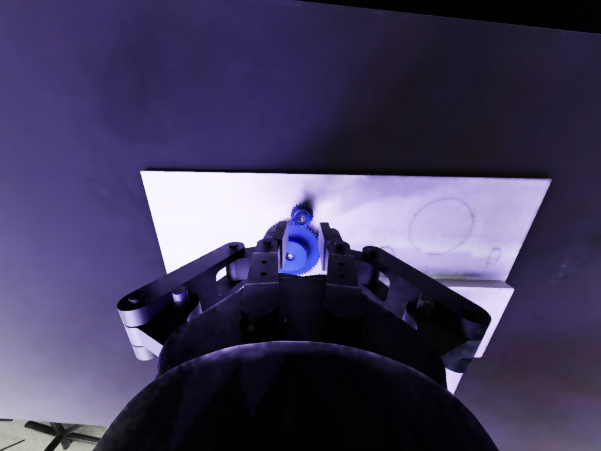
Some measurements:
Q1. Give the depth of the surface at (167, 125) relative to the camera. Give it in centimetres. Number only.
A1. 18.0

Q2. What distance is the surface at (272, 194) from the camera at in centimetres? Number only.
A2. 19.4

Q3. State how much farther from the camera the surface at (64, 369) is than the surface at (29, 42). Give it in centimetres. Number only.
A3. 14.1

Q4. Which is farther out, the surface at (584, 219) or the surface at (290, 38)?
A4. surface at (584, 219)

